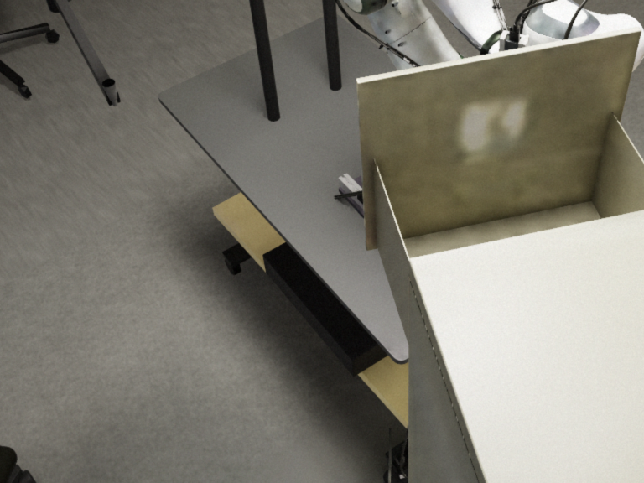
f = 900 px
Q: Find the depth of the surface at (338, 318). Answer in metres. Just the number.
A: 2.59
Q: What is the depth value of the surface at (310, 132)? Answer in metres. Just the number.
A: 2.34
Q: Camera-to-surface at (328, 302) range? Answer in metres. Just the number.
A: 2.63
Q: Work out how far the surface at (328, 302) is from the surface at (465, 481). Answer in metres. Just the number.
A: 1.86
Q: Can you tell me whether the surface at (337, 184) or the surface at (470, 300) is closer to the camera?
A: surface at (470, 300)
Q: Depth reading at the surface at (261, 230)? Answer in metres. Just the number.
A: 2.95
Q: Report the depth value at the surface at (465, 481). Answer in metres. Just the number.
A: 0.77
